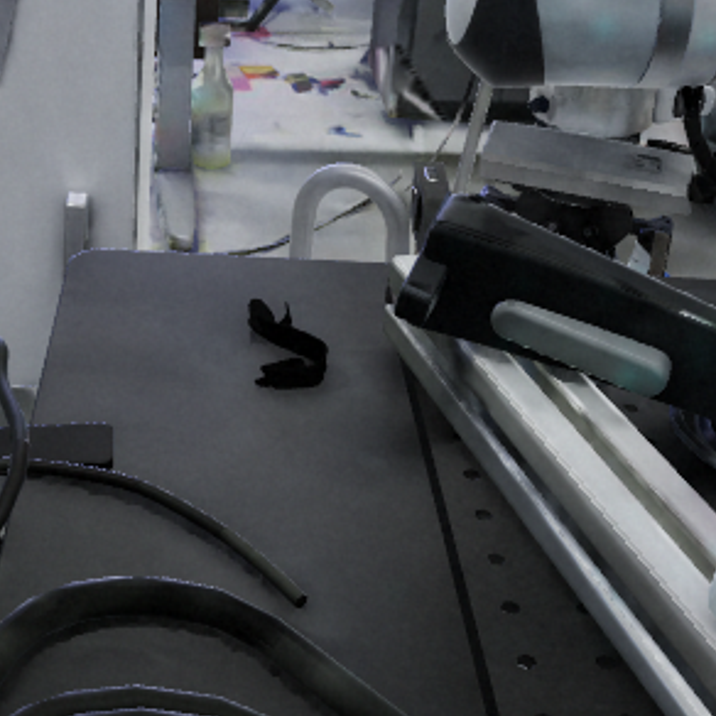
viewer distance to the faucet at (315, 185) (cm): 108.0
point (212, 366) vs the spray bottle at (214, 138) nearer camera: point (212, 366)
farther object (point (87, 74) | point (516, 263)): point (87, 74)
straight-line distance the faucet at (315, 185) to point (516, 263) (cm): 59.6
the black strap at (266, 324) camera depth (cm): 62.2
